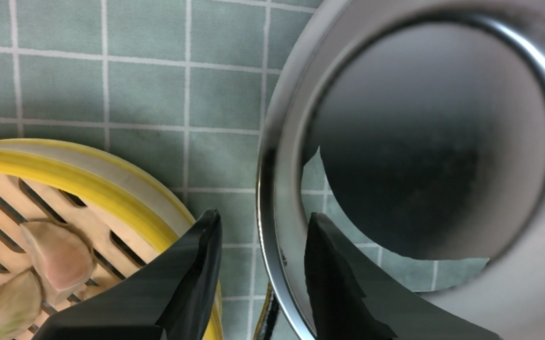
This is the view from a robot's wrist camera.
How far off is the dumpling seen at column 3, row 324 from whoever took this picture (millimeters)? Around 167 mm
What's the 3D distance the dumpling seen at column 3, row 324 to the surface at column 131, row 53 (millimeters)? Around 160 mm
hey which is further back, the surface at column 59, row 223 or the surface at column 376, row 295 The surface at column 59, row 223
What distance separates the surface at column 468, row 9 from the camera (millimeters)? Around 224 mm
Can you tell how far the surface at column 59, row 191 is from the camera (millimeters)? Around 177 mm
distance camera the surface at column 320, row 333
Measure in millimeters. Around 98 mm
